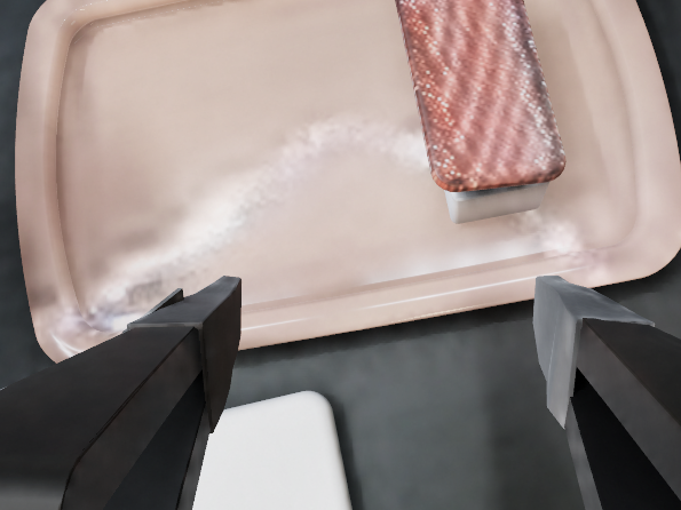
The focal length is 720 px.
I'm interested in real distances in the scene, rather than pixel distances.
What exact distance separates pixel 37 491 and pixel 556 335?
91 mm

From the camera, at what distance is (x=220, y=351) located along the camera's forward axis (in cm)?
13.5

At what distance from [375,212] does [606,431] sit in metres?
0.140

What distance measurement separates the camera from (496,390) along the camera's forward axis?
23.3cm

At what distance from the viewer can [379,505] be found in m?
0.228

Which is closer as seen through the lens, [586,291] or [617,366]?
[617,366]

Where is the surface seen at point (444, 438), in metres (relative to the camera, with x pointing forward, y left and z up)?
(0.231, -0.033, -0.059)

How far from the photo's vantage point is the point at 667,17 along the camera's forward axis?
26.1 cm

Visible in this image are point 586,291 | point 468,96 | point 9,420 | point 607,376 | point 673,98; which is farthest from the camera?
point 673,98

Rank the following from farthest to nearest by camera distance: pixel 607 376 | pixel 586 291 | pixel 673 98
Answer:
pixel 673 98
pixel 586 291
pixel 607 376

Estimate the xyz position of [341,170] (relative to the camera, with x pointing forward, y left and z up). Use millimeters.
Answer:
(257, 0, 30)

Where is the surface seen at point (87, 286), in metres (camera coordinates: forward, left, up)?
(0.257, 0.088, -0.011)

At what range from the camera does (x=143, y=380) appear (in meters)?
0.100

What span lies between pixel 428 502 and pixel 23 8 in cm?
24.6

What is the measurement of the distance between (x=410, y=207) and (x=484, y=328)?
49mm

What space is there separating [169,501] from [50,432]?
38 mm

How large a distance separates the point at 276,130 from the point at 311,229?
1.59 inches

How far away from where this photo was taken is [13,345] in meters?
0.258

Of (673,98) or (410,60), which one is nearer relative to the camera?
(410,60)

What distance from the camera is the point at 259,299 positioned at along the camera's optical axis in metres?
0.248

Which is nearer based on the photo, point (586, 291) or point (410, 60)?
point (586, 291)

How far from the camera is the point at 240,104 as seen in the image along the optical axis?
0.269m

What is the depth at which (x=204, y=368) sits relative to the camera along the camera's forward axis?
0.129 metres
